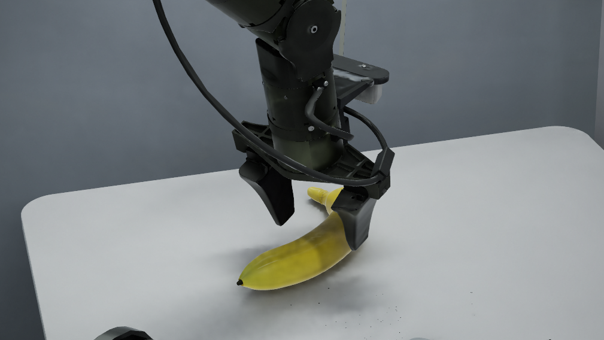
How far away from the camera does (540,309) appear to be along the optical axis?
111.5 cm

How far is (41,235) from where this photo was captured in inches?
47.96

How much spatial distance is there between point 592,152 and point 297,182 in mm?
307

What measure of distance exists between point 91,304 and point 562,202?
0.46 meters

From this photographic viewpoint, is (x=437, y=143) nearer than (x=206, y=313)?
No

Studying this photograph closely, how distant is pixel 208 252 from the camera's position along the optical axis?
3.913 ft

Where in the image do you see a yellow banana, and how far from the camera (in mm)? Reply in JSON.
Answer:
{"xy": [313, 251], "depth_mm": 1137}

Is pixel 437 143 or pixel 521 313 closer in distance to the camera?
pixel 521 313

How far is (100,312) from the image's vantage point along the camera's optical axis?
1.11m

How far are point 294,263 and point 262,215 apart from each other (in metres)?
0.13

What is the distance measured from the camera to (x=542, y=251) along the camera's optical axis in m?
1.19

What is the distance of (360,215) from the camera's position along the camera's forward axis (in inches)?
42.82

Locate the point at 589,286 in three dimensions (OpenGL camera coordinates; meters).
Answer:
(0.248, -0.100, -1.144)

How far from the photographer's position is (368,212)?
1109 millimetres

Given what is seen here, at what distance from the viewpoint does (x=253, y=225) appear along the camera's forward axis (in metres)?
1.23

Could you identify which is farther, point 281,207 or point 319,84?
point 281,207

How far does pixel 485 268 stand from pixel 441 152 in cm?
21.4

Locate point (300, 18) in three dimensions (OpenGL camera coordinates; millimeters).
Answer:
(-1, 111, -976)
